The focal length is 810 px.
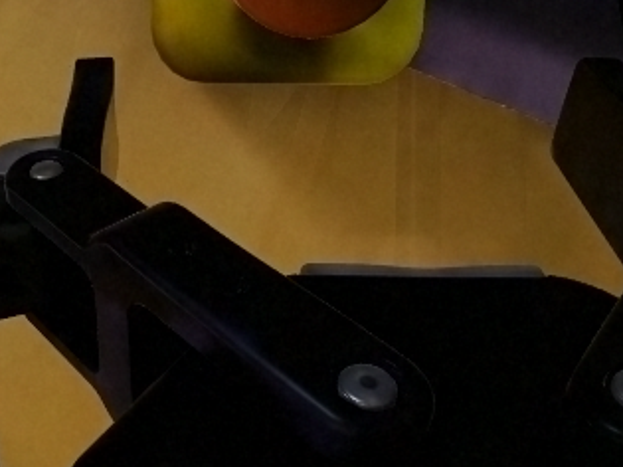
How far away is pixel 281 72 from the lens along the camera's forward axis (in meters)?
0.208

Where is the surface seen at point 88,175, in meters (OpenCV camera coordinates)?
(-0.031, -0.008, 0.109)

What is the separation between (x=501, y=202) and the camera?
0.293 metres

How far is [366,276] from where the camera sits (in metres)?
0.103

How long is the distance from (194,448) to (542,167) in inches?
9.18

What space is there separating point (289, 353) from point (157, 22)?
140 millimetres

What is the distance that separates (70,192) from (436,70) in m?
0.181

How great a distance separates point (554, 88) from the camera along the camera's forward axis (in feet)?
0.898

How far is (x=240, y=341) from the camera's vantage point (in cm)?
8.1

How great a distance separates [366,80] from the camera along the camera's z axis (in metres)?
0.214

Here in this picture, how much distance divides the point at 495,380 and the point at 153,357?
1.60 inches

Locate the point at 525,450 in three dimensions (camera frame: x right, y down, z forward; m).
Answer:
(0.020, 0.021, 0.084)

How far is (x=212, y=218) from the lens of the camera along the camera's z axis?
0.912 ft

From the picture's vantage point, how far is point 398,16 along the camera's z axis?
0.685 feet

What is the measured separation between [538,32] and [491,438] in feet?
0.678

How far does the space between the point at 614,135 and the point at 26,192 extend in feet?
0.327

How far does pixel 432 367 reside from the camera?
9.2 centimetres

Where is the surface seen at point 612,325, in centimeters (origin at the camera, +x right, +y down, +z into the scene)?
(3.0, 0.9, 9.1)
